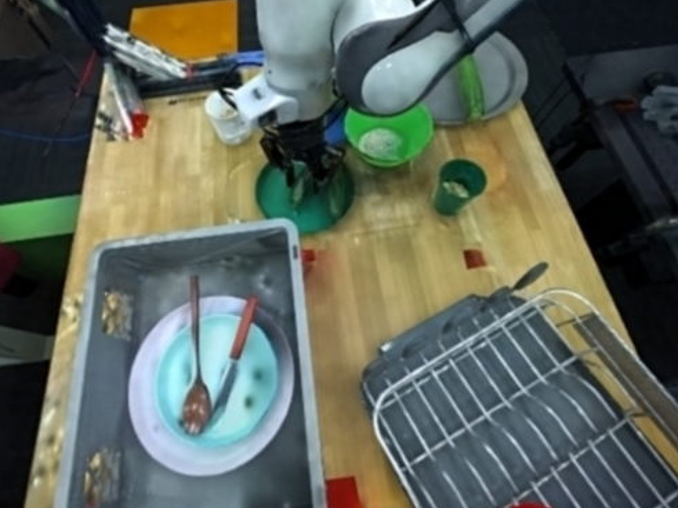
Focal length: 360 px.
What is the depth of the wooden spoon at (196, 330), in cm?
51.8
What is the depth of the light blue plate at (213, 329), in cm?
54.5
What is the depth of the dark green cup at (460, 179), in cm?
57.8
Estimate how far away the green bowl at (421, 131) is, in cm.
65.5
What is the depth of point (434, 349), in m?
0.530
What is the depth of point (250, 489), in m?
0.485
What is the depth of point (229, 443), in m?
0.505
